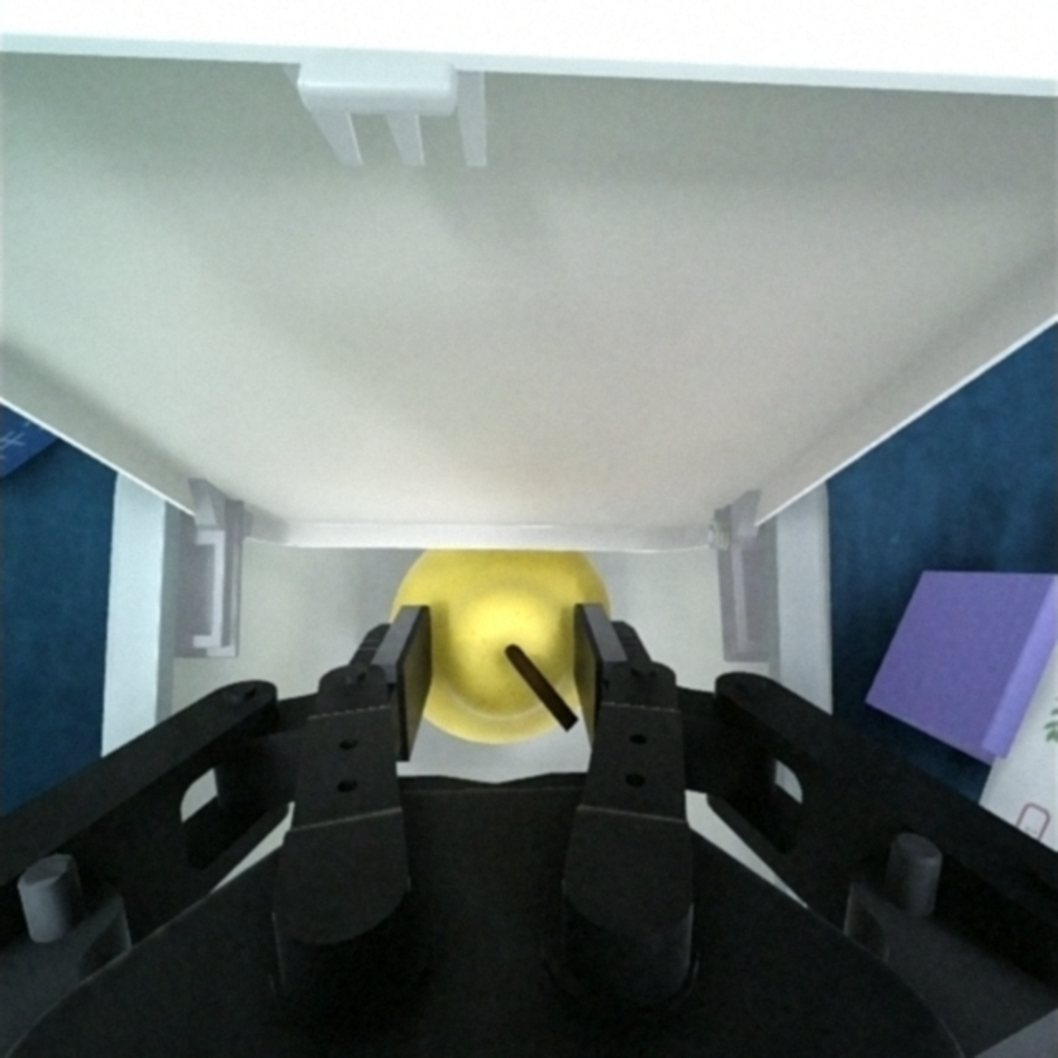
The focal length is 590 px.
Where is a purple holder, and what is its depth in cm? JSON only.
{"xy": [949, 662], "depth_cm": 25.1}
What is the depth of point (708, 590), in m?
0.18
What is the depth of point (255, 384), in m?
0.08
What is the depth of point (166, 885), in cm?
8.4
